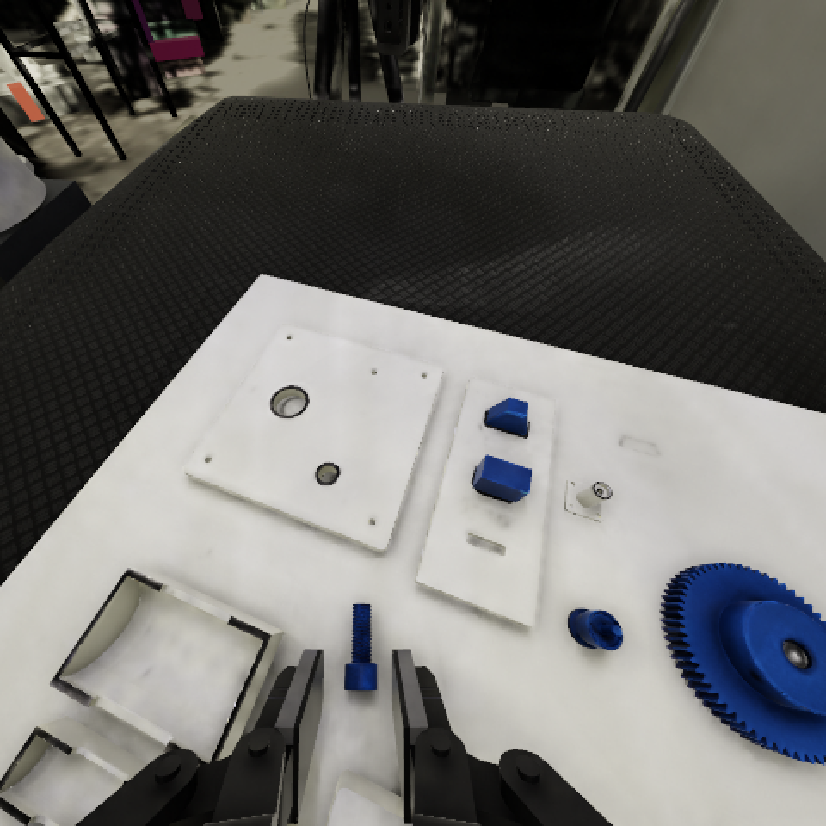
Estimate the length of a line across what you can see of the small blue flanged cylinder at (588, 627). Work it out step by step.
Actual span ~ 2.1 cm
Edges: (568, 626), (622, 631)
Span in pixels = sqrt((622 - 568)**2 + (631 - 626)**2) = 54 px
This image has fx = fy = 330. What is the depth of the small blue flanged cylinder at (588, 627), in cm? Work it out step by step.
Depth = focal length * actual span / span in pixels = 330 * 2.1 / 54 = 12.8 cm
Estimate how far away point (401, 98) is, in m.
0.520
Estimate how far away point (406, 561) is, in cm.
15.2
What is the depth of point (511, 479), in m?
0.147
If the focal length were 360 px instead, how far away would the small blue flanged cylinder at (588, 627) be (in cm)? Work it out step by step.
Depth = focal length * actual span / span in pixels = 360 * 2.1 / 54 = 14.0 cm
